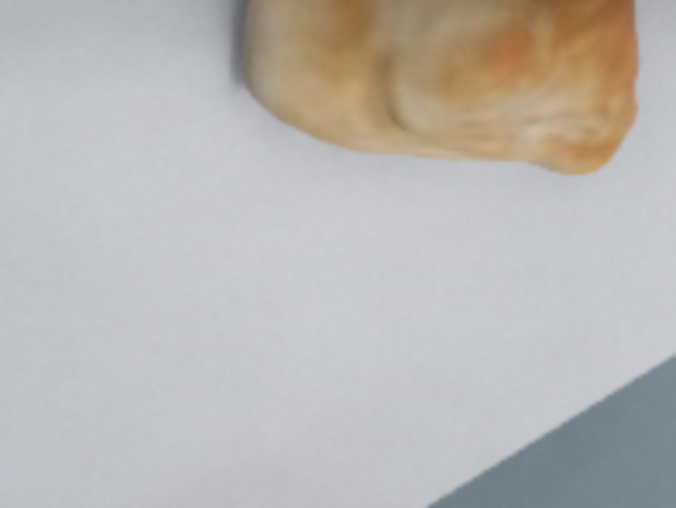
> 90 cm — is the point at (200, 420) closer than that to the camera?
yes
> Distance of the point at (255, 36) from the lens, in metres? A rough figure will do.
approx. 0.32 m
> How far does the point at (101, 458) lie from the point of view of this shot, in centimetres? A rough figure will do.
approx. 38 cm
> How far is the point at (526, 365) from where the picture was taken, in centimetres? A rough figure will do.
approx. 45 cm
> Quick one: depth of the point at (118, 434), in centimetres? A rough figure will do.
approx. 38 cm
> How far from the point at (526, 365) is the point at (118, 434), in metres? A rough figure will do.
approx. 0.14 m
